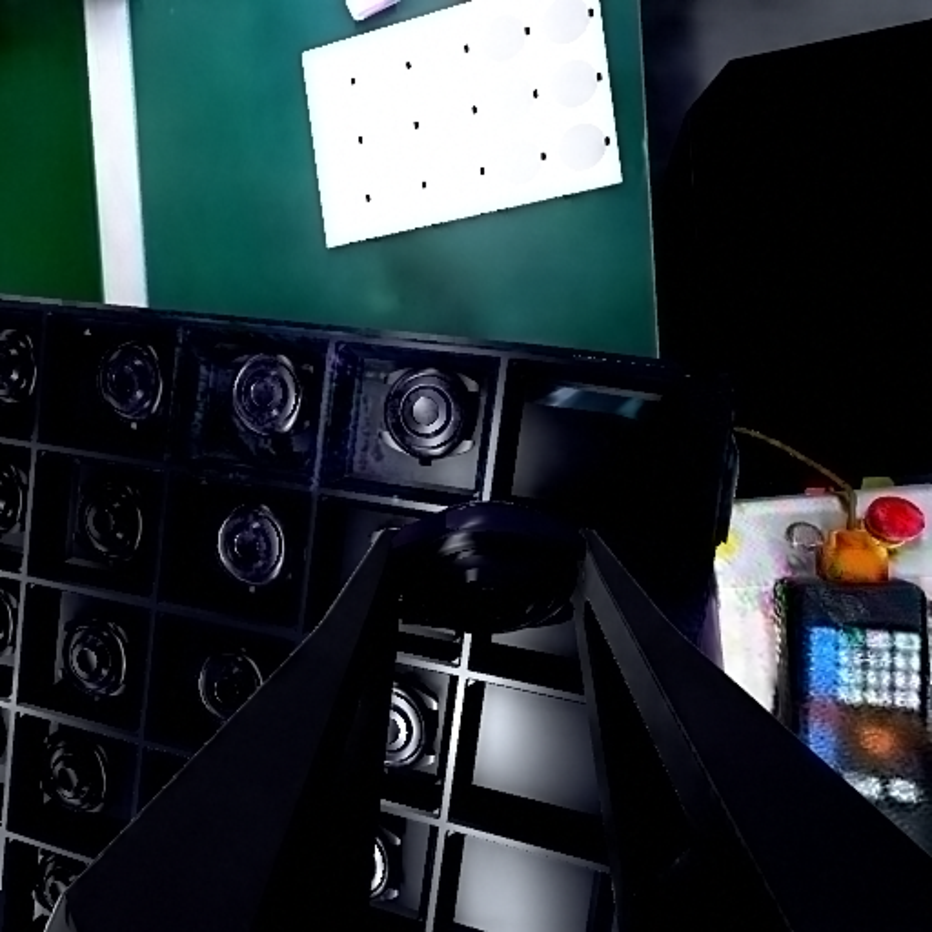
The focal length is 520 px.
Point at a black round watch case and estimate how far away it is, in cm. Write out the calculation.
Pixel: (273, 379)
Endpoints: (269, 444), (273, 349)
Apparent span = √((273 - 269)² + (444 - 349)²) = 95 px
Actual span ≈ 4.1 cm
Distance = focal length · actual span / apparent span = 520 · 4.1 / 95 = 22.4 cm
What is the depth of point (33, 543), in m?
0.247
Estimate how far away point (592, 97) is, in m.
0.377
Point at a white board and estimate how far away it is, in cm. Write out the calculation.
Pixel: (536, 66)
Endpoints: (438, 11), (482, 212)
Apparent span = √((482 - 438)² + (212 - 11)²) = 206 px
Actual span ≈ 15.8 cm
Distance = focal length · actual span / apparent span = 520 · 15.8 / 206 = 39.9 cm
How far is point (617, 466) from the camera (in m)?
0.211
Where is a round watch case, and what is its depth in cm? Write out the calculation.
Pixel: (104, 532)
Endpoints: (111, 566), (121, 478)
Apparent span = √((121 - 111)² + (566 - 478)²) = 89 px
Actual span ≈ 4.3 cm
Distance = focal length · actual span / apparent span = 520 · 4.3 / 89 = 25.1 cm
